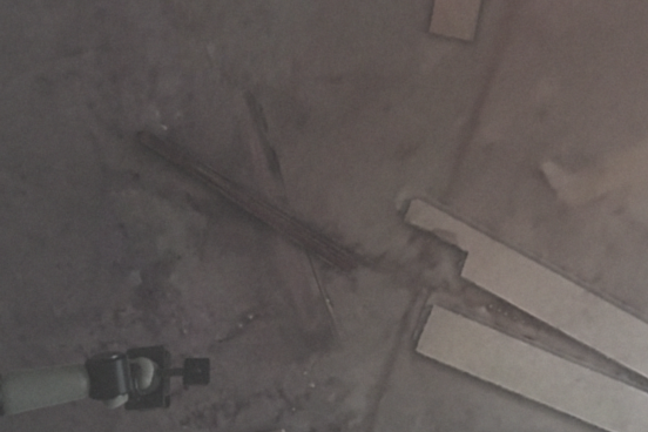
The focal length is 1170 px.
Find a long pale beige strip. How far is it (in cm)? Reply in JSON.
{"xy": [643, 348], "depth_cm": 224.9}
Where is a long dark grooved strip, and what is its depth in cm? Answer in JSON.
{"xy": [268, 217], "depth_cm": 220.6}
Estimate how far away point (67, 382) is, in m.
1.726
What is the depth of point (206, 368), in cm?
191.3
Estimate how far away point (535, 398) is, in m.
2.194
